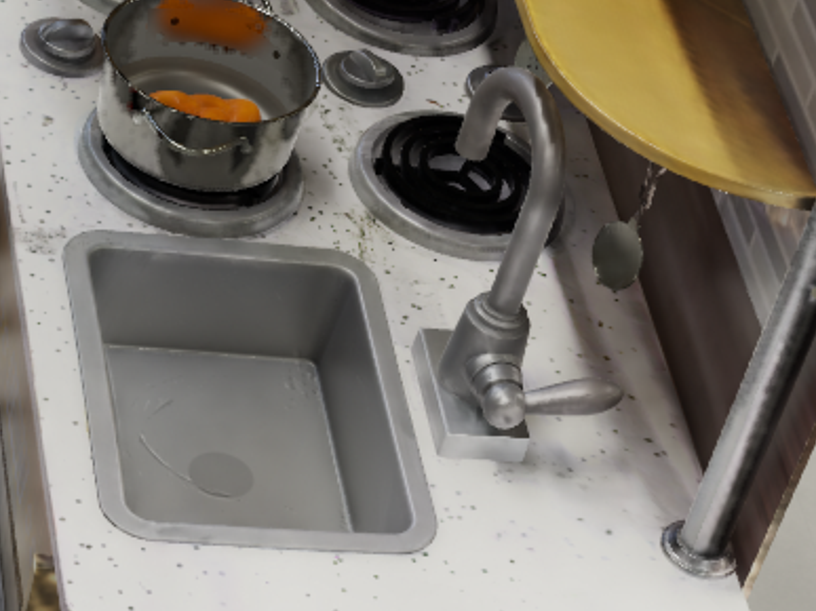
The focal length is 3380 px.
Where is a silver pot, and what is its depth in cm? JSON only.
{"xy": [201, 24], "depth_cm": 203.1}
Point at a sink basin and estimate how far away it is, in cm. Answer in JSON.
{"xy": [300, 340], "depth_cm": 201.7}
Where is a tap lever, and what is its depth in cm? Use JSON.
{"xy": [494, 384], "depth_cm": 187.6}
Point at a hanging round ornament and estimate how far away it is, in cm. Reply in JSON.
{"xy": [620, 262], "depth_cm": 194.8}
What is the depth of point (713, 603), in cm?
187.0
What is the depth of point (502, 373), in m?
1.88
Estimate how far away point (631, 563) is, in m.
1.88
